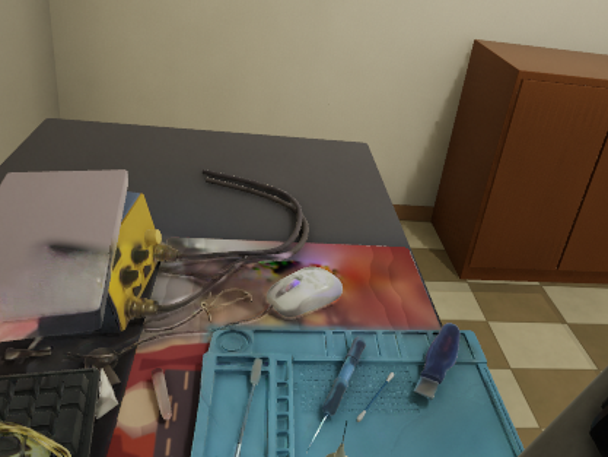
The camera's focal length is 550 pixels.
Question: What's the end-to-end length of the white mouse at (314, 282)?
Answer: roughly 8.9 cm

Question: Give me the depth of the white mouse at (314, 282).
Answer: roughly 66.4 cm

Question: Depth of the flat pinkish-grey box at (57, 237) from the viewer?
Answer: roughly 53.9 cm

